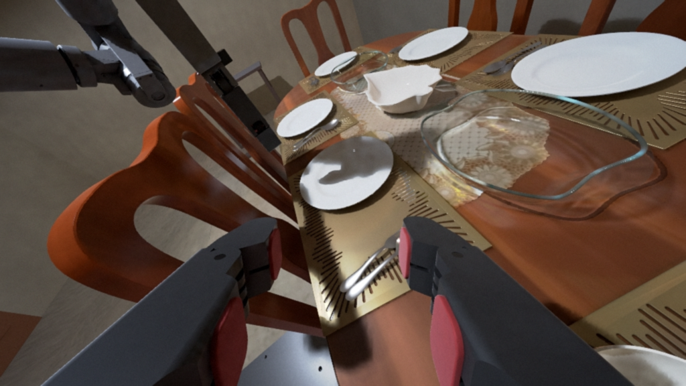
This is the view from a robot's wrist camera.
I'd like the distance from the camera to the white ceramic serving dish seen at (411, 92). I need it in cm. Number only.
68.3

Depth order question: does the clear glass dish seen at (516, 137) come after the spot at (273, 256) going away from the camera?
Yes

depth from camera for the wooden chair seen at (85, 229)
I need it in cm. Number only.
17.3

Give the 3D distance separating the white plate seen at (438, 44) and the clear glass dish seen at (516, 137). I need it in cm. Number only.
66.0

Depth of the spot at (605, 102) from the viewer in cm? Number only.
39.6

